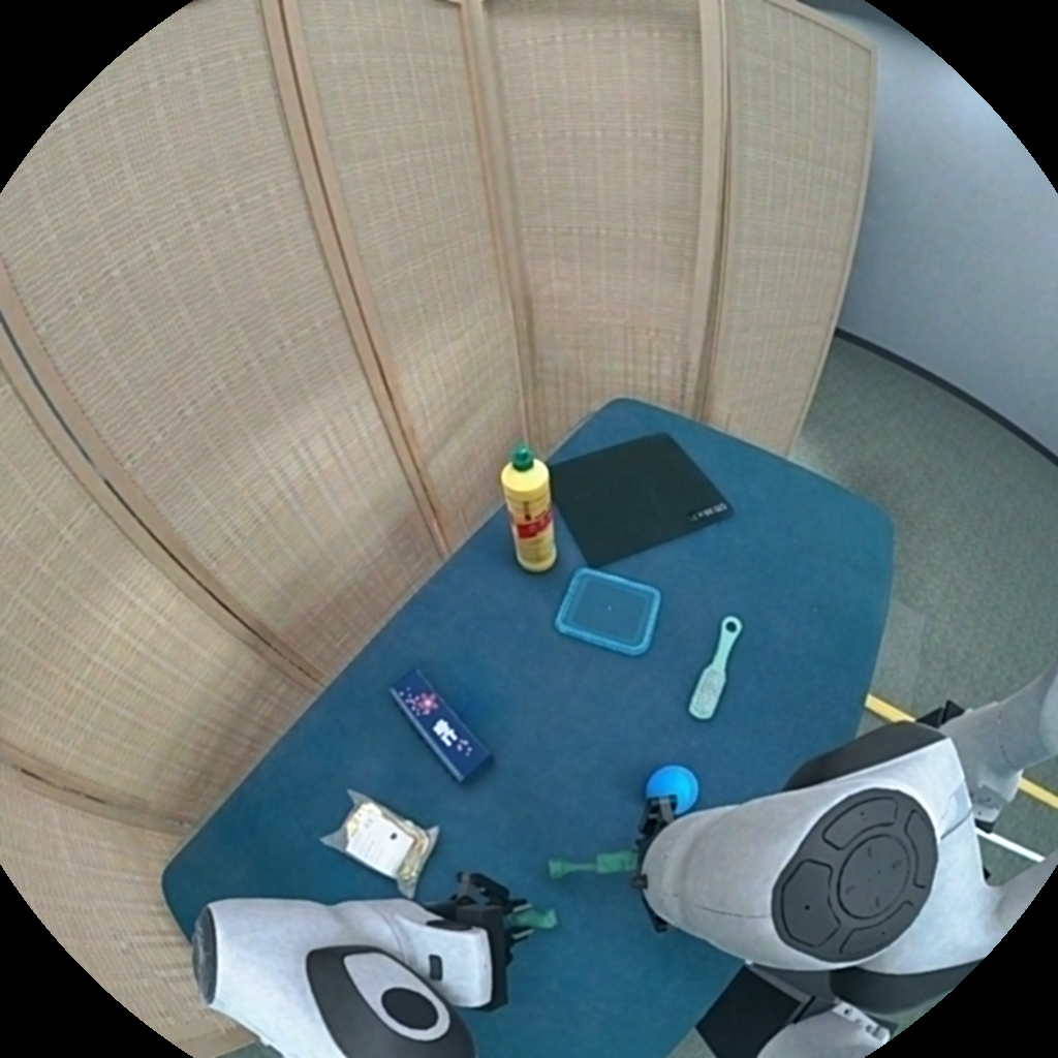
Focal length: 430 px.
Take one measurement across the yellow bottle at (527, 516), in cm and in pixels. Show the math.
Physical span ≈ 5.7 cm
Edges: (510, 518), (551, 514)
Apparent span = √((551 - 510)² + (518 - 514)²) = 41 px
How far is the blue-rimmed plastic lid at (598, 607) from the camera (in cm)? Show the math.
Physical span ≈ 13.8 cm
Edges: (565, 597), (654, 625)
Apparent span = √((654 - 565)² + (625 - 597)²) = 93 px
Distance = focal length × physical span / apparent span = 430 × 13.8 / 93 = 63.8 cm
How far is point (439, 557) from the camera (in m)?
1.138
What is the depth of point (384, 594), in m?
1.012
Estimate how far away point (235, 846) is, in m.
0.409
